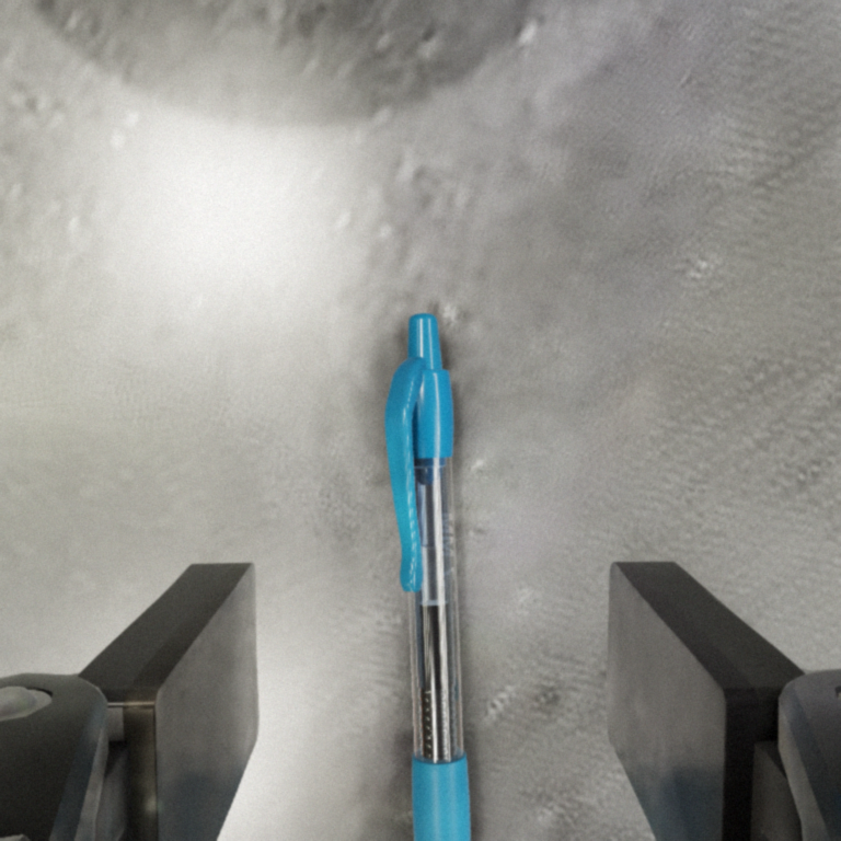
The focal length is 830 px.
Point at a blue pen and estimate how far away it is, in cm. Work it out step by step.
Pixel: (415, 464)
Opposite edges: (399, 578), (456, 576)
Apparent span = √((456 - 399)² + (578 - 576)²) = 57 px
Real span ≈ 1.2 cm
Distance = focal length × real span / apparent span = 830 × 1.2 / 57 = 17.5 cm
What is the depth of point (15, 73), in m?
0.177
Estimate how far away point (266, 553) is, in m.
0.173
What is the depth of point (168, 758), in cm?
6.3
